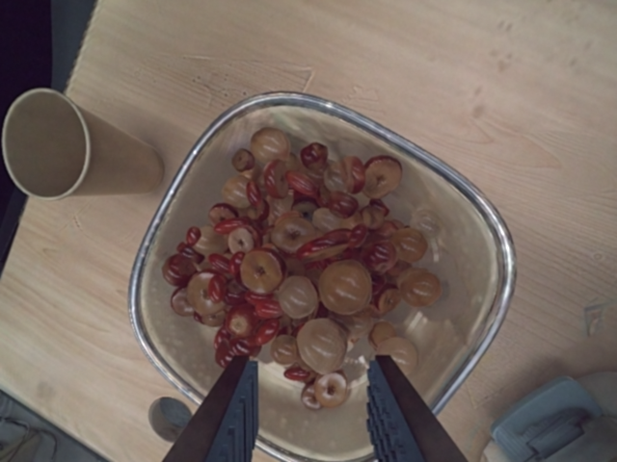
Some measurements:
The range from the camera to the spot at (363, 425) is 114 millimetres.
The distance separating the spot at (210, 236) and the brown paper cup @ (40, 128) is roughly 190 millimetres.
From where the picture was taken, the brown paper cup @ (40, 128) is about 189 millimetres away.
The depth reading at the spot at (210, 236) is 118 millimetres.
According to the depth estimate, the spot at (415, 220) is 112 millimetres from the camera.
